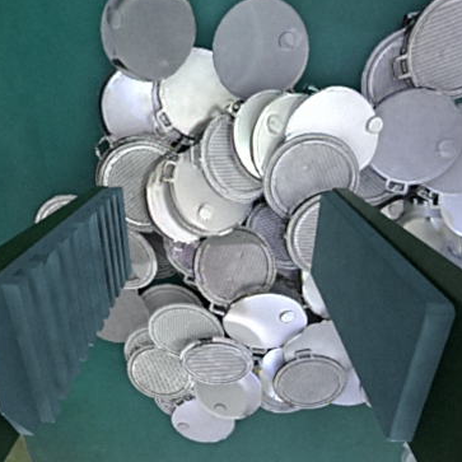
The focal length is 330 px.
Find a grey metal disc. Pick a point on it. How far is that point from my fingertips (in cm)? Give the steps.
Where the fingertips would meet: at (218, 233), depth ≈ 8.4 cm
Grey metal disc: at (241, 56), depth ≈ 14.5 cm
Ahead = object depth - fingertip depth = 14.5 - 8.4 = 6.1 cm
Right of the fingertips ≈ 1.2 cm
Down from the fingertips ≈ -7.7 cm
Total distance = √(ahead² + right² + down²) = √(6.1² + 1.2² + (-7.7)²) = 9.9 cm
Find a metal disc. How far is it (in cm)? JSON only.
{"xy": [321, 385], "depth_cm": 18.9}
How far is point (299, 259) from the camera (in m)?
0.155
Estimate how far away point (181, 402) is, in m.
0.211
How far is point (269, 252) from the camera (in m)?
0.165
